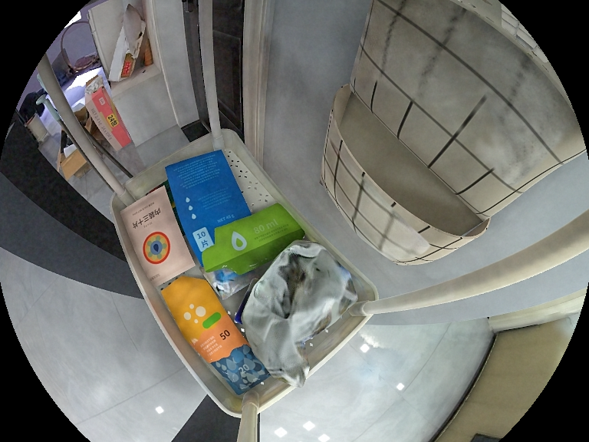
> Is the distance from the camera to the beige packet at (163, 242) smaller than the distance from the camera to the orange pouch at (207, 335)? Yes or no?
no
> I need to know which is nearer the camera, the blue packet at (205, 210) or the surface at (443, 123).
the surface at (443, 123)
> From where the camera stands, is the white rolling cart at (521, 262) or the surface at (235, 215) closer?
the white rolling cart at (521, 262)
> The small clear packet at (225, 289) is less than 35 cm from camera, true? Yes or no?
yes
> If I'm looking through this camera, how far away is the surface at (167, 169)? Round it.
about 28 cm
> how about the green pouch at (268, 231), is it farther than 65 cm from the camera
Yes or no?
no
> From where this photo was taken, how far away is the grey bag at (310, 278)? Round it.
about 25 cm
